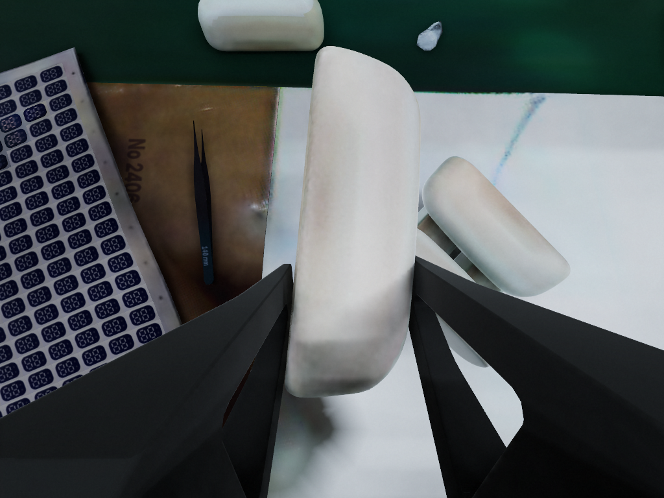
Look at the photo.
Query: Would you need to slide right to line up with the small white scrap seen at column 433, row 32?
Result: yep
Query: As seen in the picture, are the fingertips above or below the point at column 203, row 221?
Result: below
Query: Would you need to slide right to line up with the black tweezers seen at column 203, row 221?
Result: nope
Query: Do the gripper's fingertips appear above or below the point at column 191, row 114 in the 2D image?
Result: below
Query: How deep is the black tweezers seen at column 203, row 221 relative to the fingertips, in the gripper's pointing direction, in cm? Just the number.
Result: 13.1
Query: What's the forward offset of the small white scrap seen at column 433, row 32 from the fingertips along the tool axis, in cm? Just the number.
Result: 25.3
